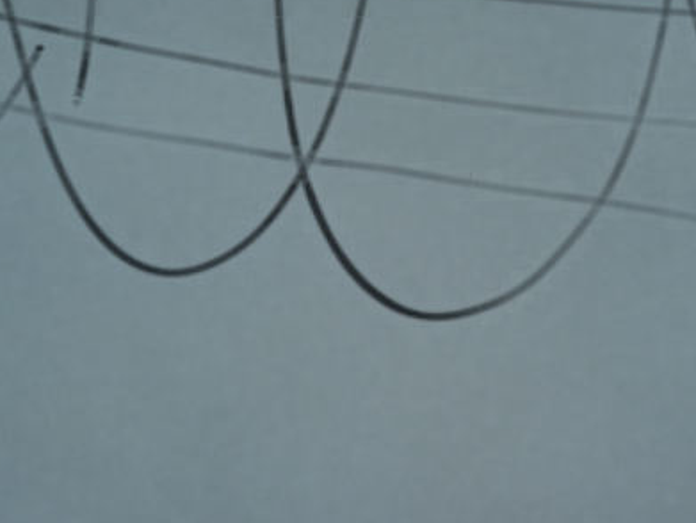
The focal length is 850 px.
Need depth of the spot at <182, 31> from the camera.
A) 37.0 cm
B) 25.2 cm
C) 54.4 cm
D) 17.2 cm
D
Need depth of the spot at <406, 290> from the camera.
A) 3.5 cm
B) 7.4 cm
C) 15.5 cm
C
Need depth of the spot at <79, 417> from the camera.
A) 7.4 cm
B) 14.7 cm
B
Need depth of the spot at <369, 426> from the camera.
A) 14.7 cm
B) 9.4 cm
A
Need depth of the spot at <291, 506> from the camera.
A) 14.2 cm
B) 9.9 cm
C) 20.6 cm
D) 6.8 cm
A
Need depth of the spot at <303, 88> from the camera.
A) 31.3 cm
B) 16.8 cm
B
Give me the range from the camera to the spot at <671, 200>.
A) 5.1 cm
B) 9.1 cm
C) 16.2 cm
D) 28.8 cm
C
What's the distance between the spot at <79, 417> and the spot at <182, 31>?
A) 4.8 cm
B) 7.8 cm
B
